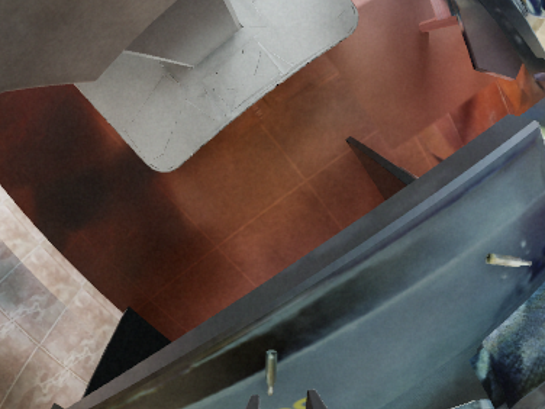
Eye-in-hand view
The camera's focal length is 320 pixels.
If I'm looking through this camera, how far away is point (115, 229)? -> That's 36 inches.
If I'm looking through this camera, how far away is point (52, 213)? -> That's 35 inches.
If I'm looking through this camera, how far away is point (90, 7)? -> That's 5 inches.
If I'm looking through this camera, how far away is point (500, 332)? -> That's 5 inches.
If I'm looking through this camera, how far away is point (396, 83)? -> That's 31 inches.
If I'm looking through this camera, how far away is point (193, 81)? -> That's 22 inches.
